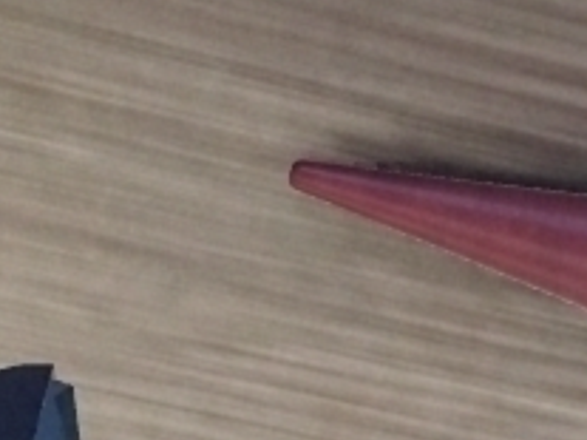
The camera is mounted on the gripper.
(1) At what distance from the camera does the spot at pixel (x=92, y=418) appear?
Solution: 0.298 m, roughly.
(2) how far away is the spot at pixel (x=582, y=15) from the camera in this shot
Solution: Estimated at 0.259 m.
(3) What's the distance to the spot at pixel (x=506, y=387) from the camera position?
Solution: Approximately 0.289 m.
